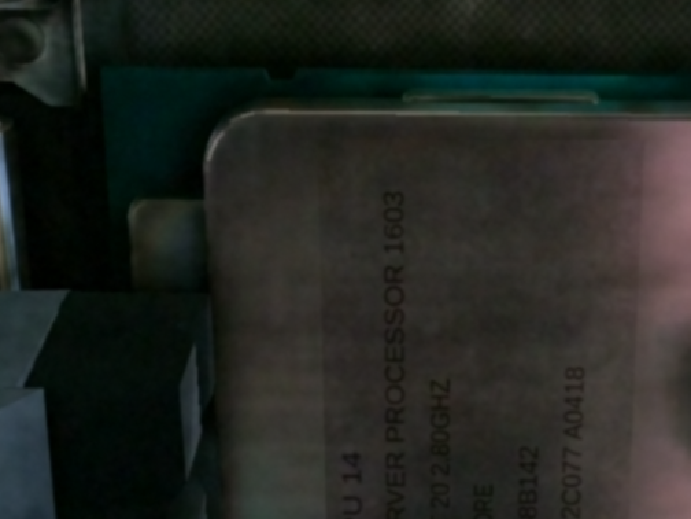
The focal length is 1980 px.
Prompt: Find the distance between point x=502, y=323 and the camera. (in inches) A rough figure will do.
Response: 5 in.

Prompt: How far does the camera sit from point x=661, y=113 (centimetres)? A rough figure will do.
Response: 13 cm.

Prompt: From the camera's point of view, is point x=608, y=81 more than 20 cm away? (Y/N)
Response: N.

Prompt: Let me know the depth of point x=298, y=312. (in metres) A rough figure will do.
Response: 0.13 m.

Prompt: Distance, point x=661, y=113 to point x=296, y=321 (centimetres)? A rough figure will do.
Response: 3 cm.

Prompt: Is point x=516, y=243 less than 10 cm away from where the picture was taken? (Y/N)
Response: N.

